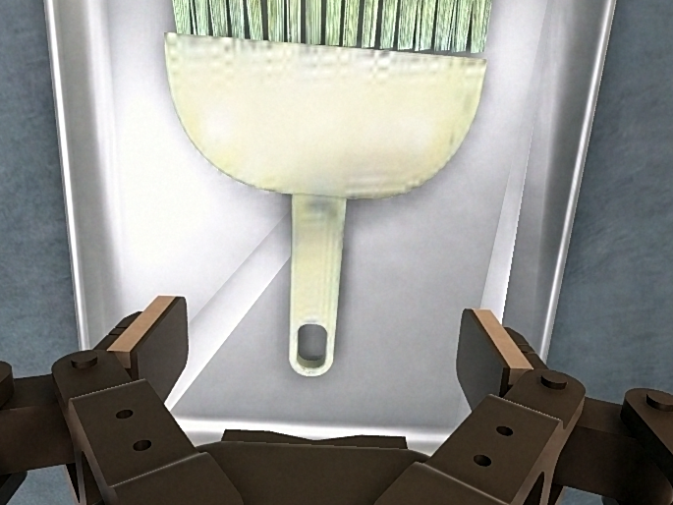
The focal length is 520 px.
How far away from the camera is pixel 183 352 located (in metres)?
0.147

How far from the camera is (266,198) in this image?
0.221 meters

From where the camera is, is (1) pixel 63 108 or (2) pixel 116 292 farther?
(2) pixel 116 292

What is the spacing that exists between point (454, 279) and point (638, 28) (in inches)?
4.82

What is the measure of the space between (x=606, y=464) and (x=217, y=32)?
184 millimetres

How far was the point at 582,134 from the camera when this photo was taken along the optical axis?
197mm

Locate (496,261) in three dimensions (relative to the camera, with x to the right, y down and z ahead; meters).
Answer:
(0.071, 0.004, 0.230)

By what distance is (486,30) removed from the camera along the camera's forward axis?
0.643ft

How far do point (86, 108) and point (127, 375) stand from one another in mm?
138

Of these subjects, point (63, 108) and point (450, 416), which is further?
point (450, 416)

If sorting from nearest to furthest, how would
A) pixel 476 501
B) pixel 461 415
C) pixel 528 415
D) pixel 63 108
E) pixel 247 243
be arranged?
pixel 476 501 < pixel 528 415 < pixel 63 108 < pixel 247 243 < pixel 461 415

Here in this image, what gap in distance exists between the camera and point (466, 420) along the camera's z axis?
0.082 meters

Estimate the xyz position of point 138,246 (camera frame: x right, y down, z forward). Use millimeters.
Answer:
(-86, -3, 225)

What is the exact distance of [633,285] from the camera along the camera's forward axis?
0.236 m

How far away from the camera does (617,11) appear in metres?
0.203

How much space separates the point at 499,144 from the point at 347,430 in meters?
0.148

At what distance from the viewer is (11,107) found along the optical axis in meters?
0.209
